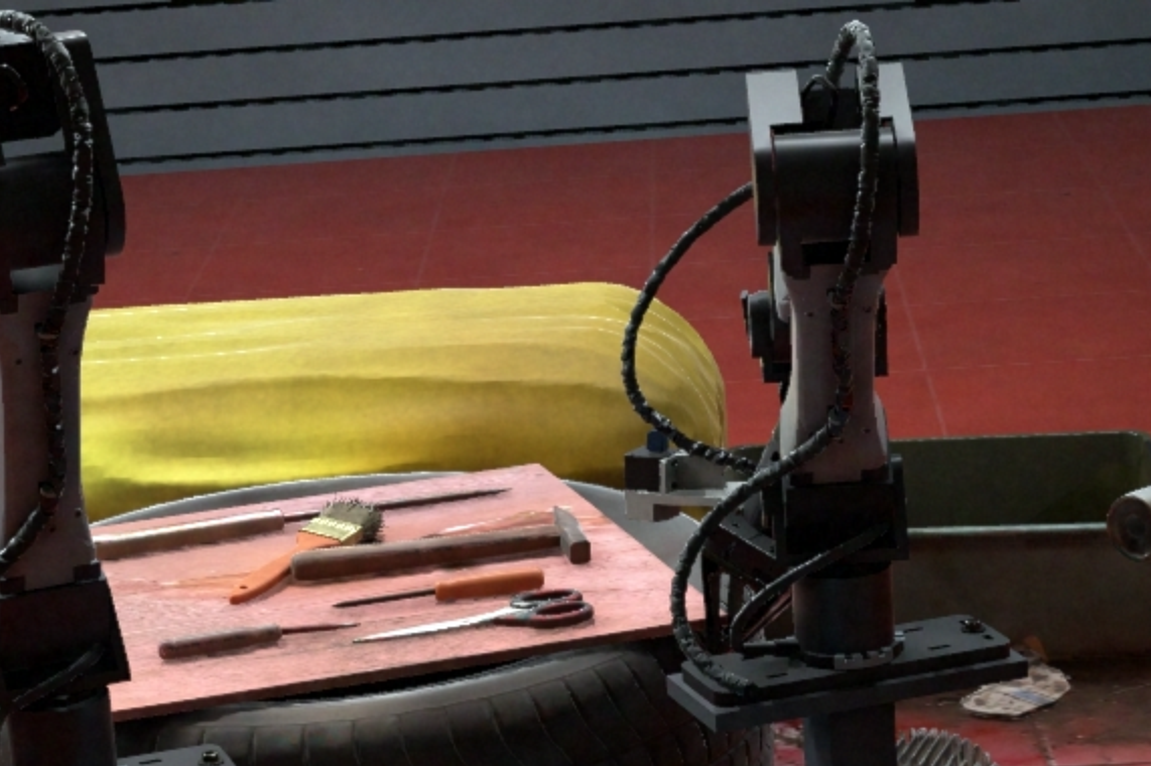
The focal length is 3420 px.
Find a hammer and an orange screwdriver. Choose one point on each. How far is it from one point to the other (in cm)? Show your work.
Hammer: pixel (363, 563), depth ≈ 243.3 cm
Orange screwdriver: pixel (448, 587), depth ≈ 236.2 cm
Difference across the image ≈ 6.1 cm
Depth difference = 243.3 − 236.2 = 7.1 cm
Distance = √(difference across the image² + depth difference²) = √(6.1² + 7.1²) = 9.4 cm
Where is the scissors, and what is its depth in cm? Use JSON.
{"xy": [551, 603], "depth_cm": 231.2}
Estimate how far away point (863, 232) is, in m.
1.895
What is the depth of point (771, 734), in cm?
244.3
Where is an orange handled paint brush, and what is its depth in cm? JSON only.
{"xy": [363, 525], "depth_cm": 250.9}
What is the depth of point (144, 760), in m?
2.056
